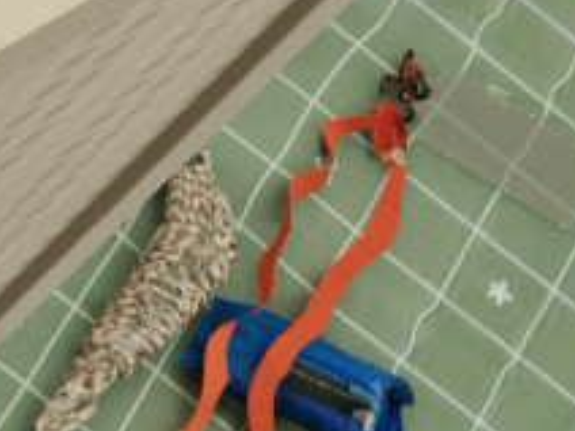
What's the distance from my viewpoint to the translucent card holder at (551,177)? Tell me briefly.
Looks like 2.36 meters.
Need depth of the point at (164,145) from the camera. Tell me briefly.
Around 1.39 meters.
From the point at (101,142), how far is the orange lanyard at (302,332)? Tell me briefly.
Just about 0.90 meters.
